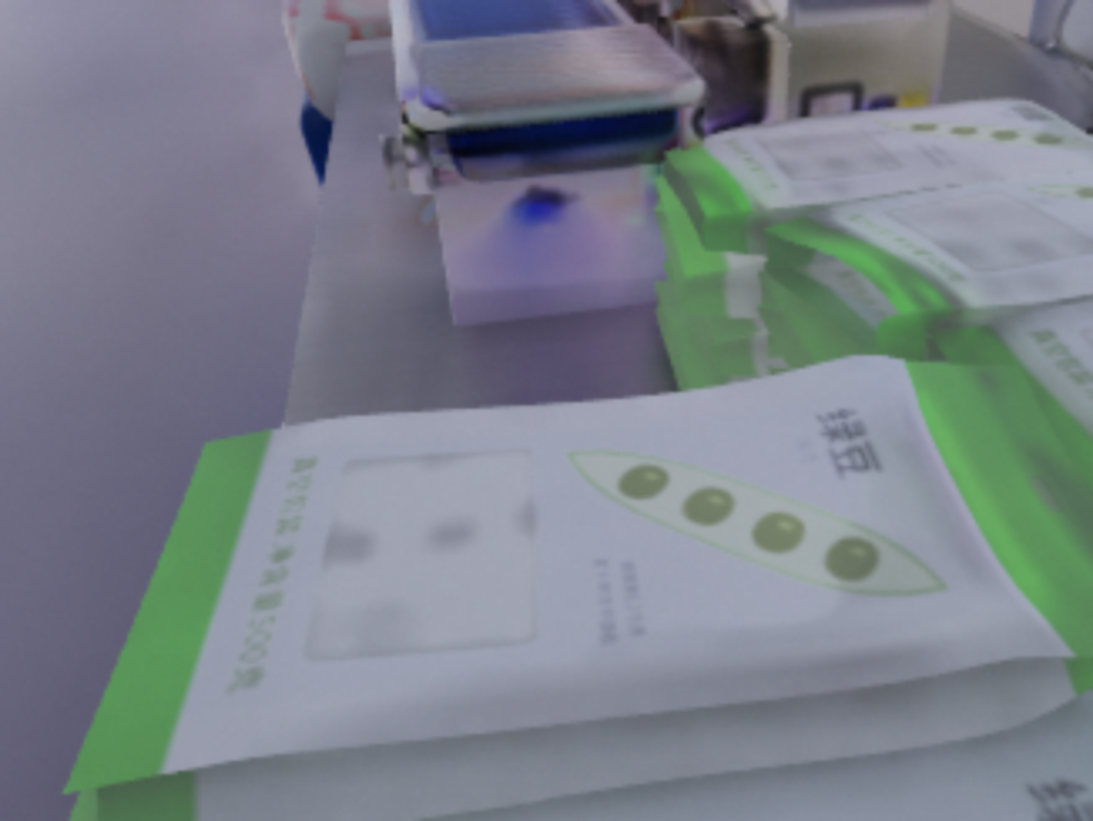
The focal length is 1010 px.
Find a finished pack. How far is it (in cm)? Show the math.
Position in the image: (863, 159)
Opposite edges: (684, 208), (1062, 117)
Span in the image = √((1062 - 684)² + (208 - 117)²) = 389 px
Real span ≈ 21.6 cm
Distance = focal length × real span / span in the image = 1010 × 21.6 / 389 = 56.1 cm
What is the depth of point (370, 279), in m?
0.712
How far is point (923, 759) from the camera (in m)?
0.246
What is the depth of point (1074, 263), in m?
0.394
